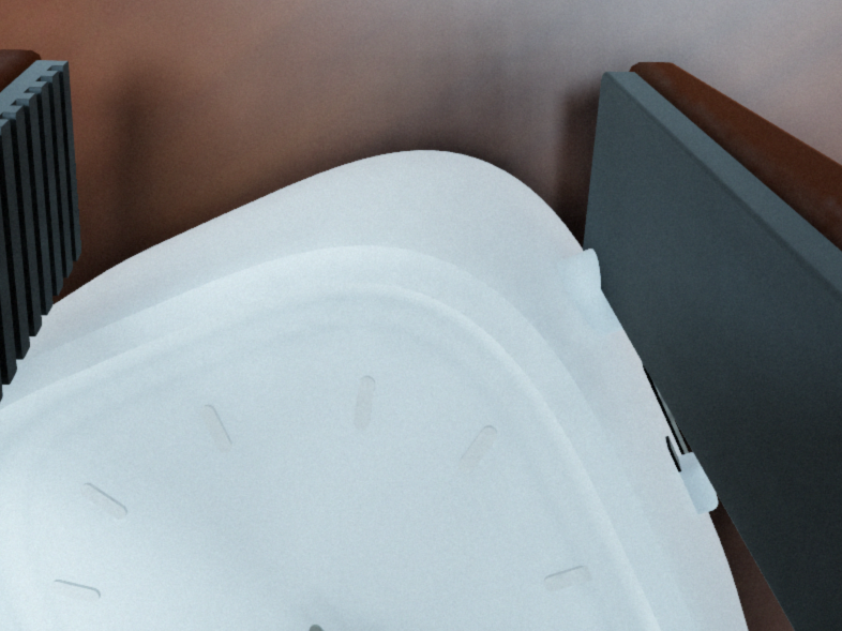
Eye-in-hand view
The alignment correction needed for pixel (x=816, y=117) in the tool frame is 56 millimeters right and 0 millimeters up.
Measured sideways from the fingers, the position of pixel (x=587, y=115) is 31 millimeters right.
